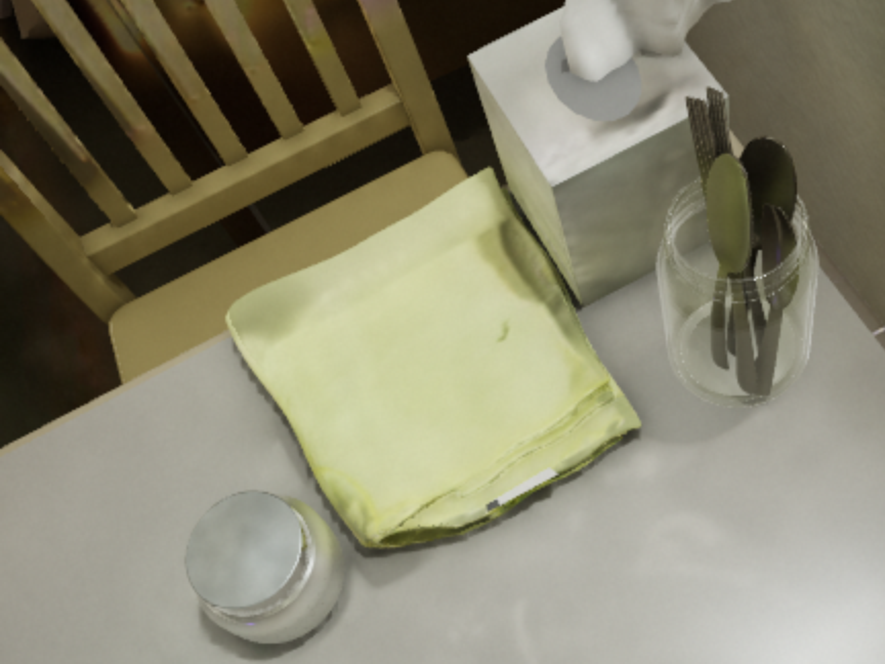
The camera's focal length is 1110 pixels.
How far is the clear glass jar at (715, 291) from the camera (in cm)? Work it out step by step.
Real size ≈ 8.1 cm
Opposite edges: (657, 285), (814, 303)
Size in pixels = sqrt((814 - 657)^2 + (303 - 285)^2) = 158 px
Depth = focal length * real size / size in pixels = 1110 * 8.1 / 158 = 56.9 cm
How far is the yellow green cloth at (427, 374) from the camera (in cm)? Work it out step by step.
Real size ≈ 18.2 cm
Opposite edges: (301, 445), (569, 296)
Size in pixels = sqrt((569 - 301)^2 + (445 - 296)^2) = 307 px
Depth = focal length * real size / size in pixels = 1110 * 18.2 / 307 = 65.8 cm
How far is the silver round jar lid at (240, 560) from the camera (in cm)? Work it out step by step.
Real size ≈ 6.6 cm
Opposite edges: (202, 599), (293, 508)
Size in pixels = sqrt((293 - 202)^2 + (599 - 508)^2) = 129 px
Depth = focal length * real size / size in pixels = 1110 * 6.6 / 129 = 56.8 cm
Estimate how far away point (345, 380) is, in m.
0.667
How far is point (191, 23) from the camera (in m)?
1.264
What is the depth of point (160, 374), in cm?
73.0
